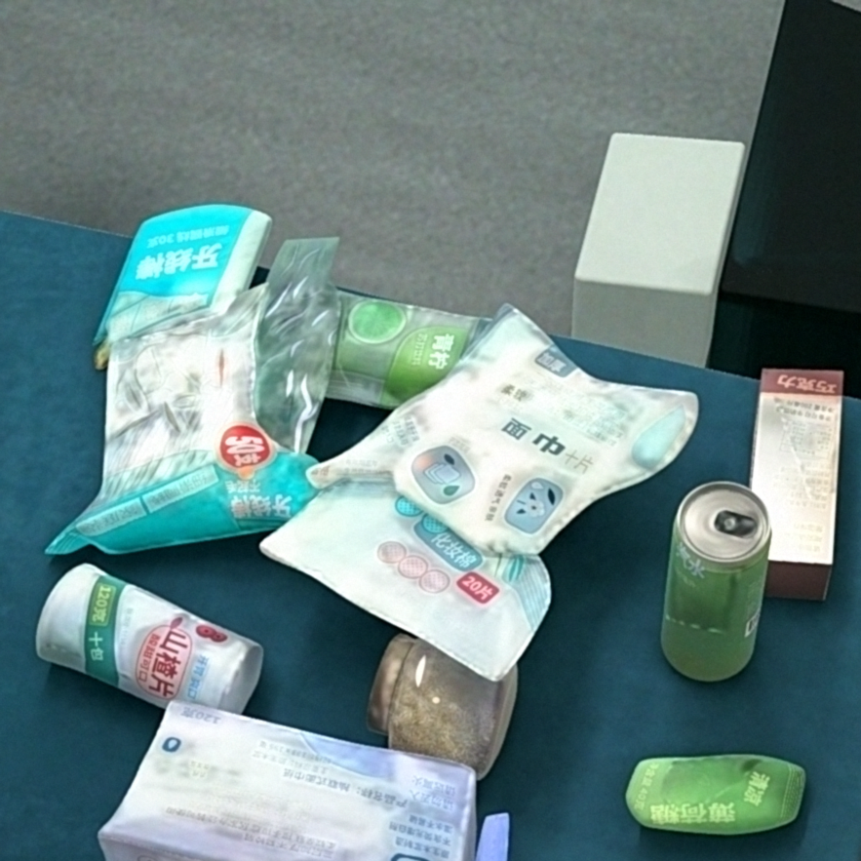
The true width of the green drink can at [736, 528] is 0.06 meters.
